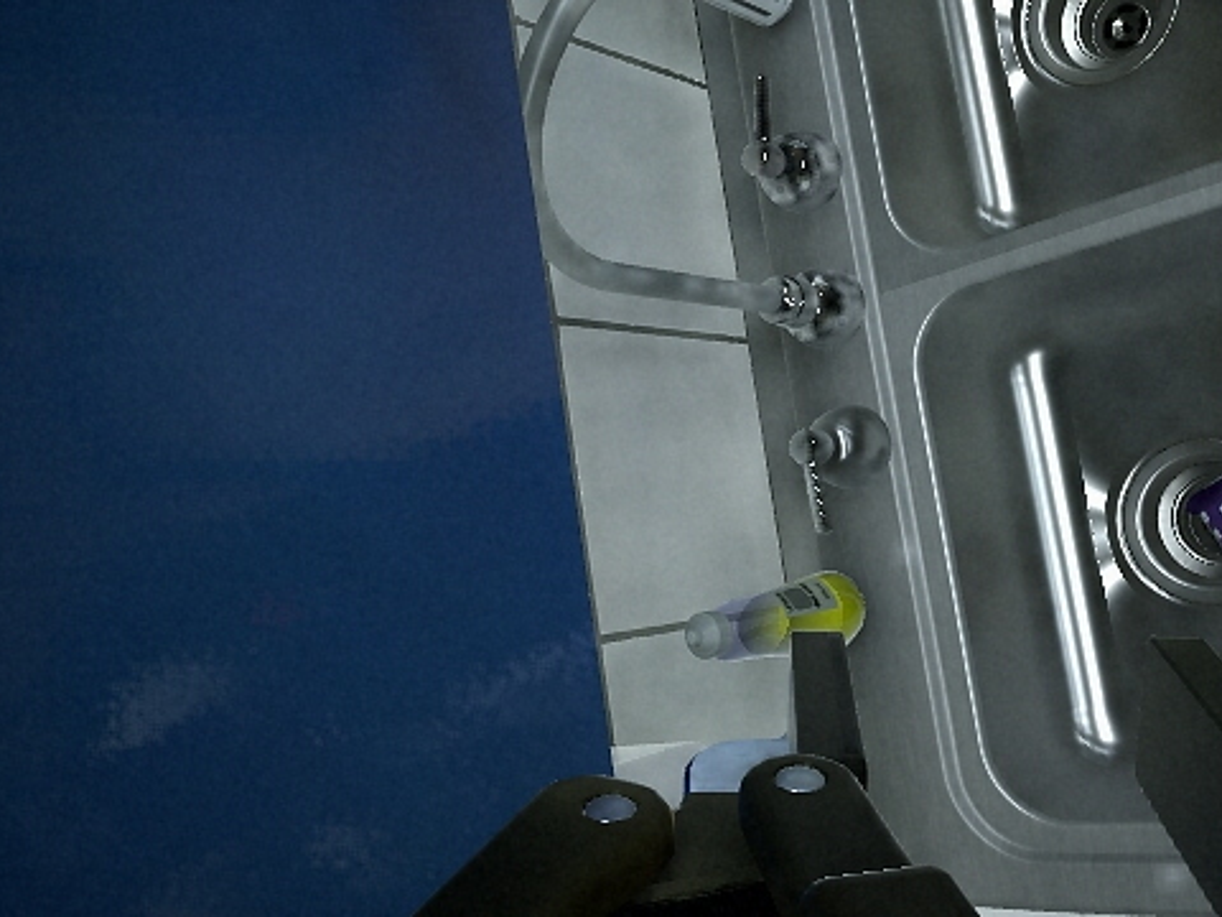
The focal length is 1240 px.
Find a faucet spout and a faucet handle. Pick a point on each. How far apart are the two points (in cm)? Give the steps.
Faucet spout: pixel (642, 281), depth ≈ 72.3 cm
Faucet handle: pixel (757, 154), depth ≈ 84.1 cm
Gap in the image plane ≈ 12.6 cm
Depth gap = 84.1 − 72.3 = 11.8 cm
Straight-line distance = √(gap in the image plane² + depth gap²) = √(12.6² + 11.8²) = 17.3 cm
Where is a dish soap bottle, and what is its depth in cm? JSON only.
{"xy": [759, 638], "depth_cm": 78.4}
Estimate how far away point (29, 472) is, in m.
0.167
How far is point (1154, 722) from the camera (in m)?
0.157
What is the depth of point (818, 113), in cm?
89.0
